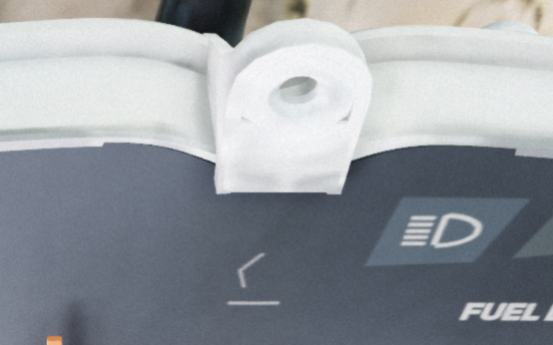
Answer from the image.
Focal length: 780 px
From the lens, the surface at (219, 184) is about 10 cm away.
The 3D distance between the surface at (408, 246) and the surface at (132, 91) comes to 5 cm.
The camera depth at the surface at (257, 285) is 12 cm.
